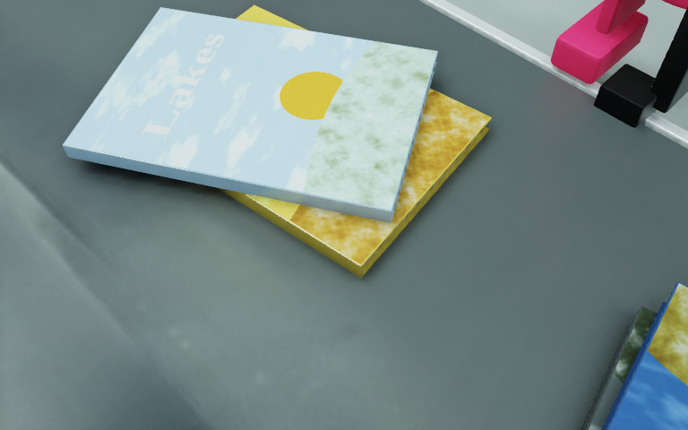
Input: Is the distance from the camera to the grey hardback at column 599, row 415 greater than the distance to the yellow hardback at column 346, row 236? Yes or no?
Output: No.
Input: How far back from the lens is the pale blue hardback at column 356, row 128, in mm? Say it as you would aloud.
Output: Four hundred thirty-seven millimetres.
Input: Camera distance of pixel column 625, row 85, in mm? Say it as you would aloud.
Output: Four hundred sixty-seven millimetres.
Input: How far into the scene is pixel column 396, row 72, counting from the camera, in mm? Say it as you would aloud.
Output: Four hundred seventy millimetres.
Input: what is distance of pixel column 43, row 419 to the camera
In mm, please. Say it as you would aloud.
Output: Three hundred forty-nine millimetres.
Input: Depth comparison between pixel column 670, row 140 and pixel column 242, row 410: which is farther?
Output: Pixel column 670, row 140.
